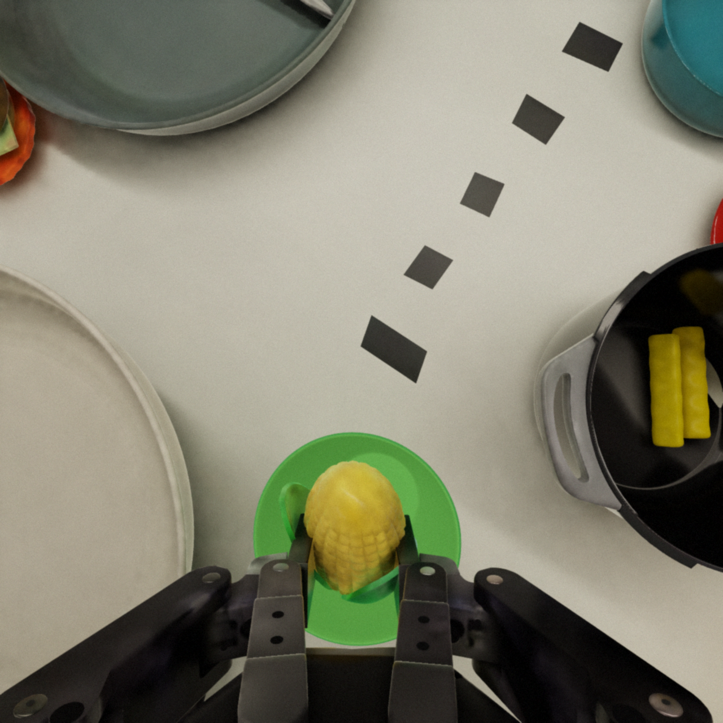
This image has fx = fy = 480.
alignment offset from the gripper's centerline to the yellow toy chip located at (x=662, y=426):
right 0.146 m; up 0.033 m
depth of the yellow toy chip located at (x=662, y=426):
0.227 m
